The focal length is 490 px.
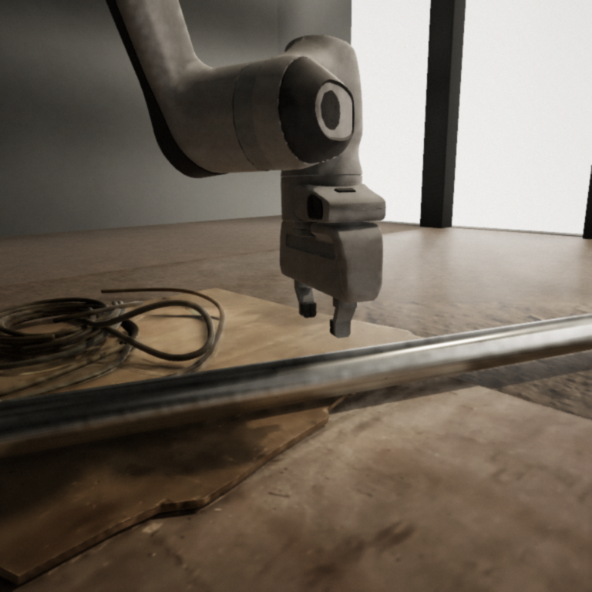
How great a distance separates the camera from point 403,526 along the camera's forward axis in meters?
0.384

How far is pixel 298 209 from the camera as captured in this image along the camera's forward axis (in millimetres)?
496

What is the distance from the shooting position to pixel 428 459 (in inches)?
18.75

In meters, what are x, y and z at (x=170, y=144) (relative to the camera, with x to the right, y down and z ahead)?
(-0.116, -0.141, 0.454)

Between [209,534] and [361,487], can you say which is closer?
[209,534]

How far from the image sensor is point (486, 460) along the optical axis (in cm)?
47.3

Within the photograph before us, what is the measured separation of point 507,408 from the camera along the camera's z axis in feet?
1.892

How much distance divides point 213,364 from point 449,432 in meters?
0.338

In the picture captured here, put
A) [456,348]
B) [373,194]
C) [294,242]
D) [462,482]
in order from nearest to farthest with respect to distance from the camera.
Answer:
[462,482] → [373,194] → [294,242] → [456,348]

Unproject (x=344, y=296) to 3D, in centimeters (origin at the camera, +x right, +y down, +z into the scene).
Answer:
(4.6, 0.0, 46.2)

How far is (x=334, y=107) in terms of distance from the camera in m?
0.423

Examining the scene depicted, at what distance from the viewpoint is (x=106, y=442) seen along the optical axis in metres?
0.496

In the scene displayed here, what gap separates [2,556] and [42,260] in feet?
5.291

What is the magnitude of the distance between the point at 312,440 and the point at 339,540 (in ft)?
0.482

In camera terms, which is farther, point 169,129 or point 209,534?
point 169,129

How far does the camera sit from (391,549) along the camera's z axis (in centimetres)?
36.1

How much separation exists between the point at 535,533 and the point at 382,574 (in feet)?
0.427
